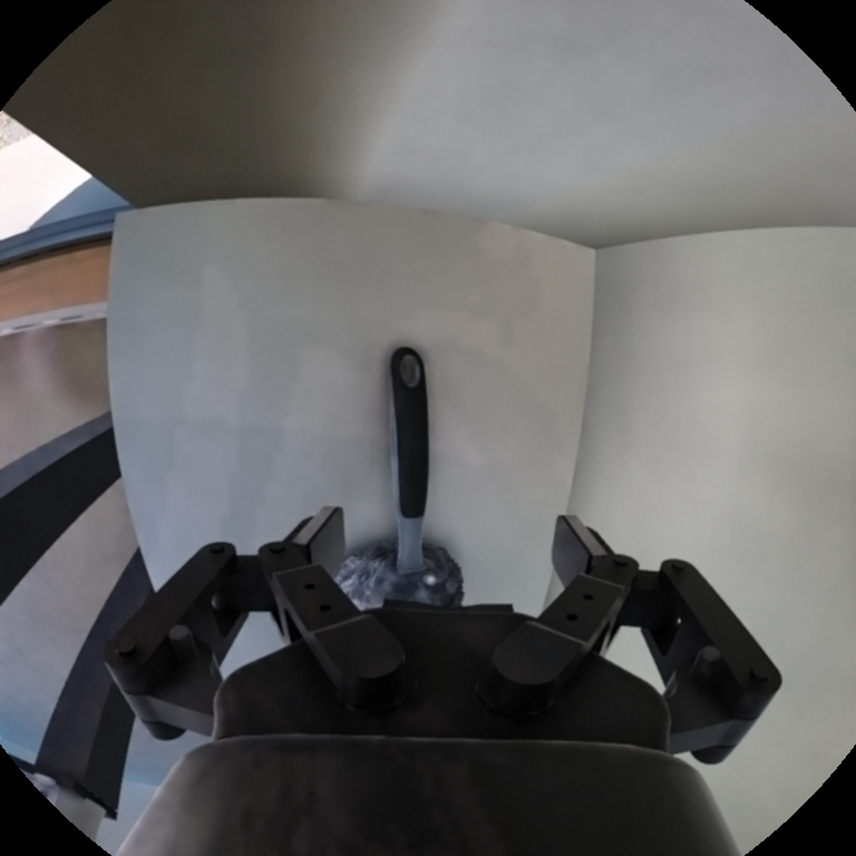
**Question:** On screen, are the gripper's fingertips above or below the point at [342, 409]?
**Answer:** below

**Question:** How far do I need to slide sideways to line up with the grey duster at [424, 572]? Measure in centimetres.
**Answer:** 1.8 to the left

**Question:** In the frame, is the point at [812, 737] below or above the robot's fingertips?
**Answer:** below

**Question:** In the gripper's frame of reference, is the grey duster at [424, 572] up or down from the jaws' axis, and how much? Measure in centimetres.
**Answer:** 8.8 down

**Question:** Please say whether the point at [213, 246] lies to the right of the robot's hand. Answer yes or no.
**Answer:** no

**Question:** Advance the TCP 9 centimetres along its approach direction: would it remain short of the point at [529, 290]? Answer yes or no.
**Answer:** yes

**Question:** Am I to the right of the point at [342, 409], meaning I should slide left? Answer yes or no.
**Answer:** yes

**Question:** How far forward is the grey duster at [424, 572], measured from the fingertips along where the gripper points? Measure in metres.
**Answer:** 0.107

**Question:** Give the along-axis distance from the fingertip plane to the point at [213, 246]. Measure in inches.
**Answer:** 2.6

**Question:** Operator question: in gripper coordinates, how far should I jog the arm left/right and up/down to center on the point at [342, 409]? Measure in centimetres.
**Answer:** 7.6 to the left; 3.7 up

